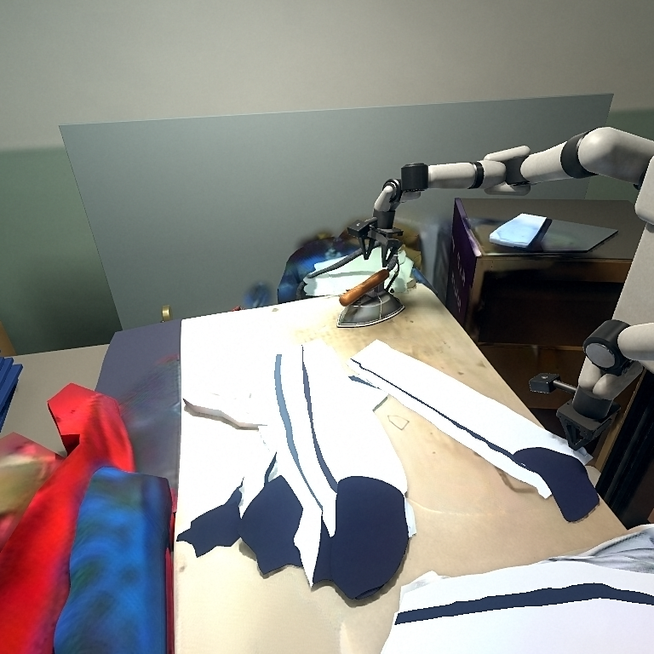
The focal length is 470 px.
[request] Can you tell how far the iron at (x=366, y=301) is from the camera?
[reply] Approximately 1.28 meters
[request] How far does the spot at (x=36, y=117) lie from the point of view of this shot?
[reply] Approximately 1.96 meters
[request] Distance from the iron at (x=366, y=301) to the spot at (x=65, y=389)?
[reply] Approximately 0.74 meters
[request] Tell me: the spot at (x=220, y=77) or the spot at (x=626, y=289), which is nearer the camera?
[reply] The spot at (x=626, y=289)
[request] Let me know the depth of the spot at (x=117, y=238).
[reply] Approximately 1.63 meters
